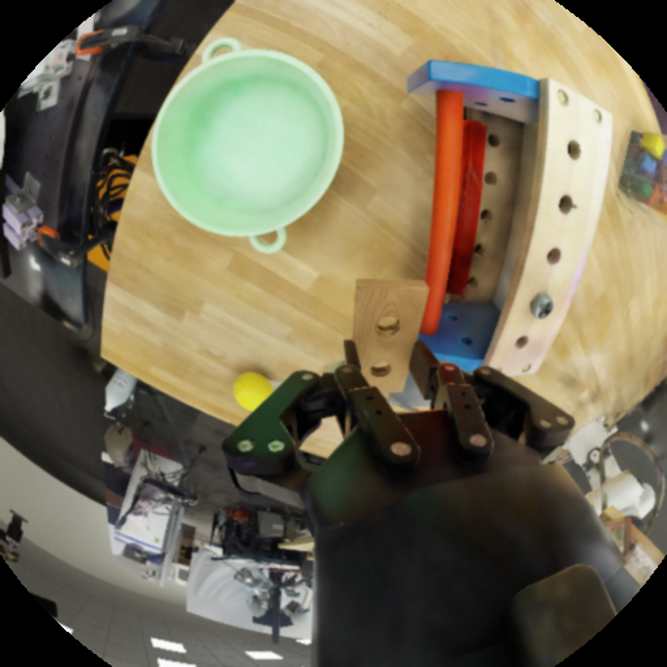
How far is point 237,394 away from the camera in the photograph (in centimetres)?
34.8

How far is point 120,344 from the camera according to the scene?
0.35 meters

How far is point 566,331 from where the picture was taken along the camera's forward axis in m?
0.35

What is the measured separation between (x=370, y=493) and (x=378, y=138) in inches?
10.35

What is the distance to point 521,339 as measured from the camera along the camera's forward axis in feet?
0.68

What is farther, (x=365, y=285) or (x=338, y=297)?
(x=338, y=297)

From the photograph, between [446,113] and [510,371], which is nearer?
[446,113]

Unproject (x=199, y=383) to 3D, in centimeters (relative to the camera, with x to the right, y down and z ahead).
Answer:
(-21.5, 8.1, 40.4)

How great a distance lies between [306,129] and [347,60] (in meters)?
0.08

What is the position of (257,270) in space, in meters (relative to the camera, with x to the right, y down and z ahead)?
(-0.083, -0.069, 0.288)

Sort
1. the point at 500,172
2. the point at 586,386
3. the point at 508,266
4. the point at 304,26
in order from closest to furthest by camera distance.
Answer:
the point at 304,26 → the point at 500,172 → the point at 508,266 → the point at 586,386

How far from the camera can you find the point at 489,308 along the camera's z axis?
11.52 inches

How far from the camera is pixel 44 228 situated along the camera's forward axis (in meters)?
0.20

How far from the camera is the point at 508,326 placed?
188 mm

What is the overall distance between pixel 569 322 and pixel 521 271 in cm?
31.2

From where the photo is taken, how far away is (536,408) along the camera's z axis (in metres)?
0.09

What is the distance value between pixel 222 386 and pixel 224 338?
10.3 centimetres
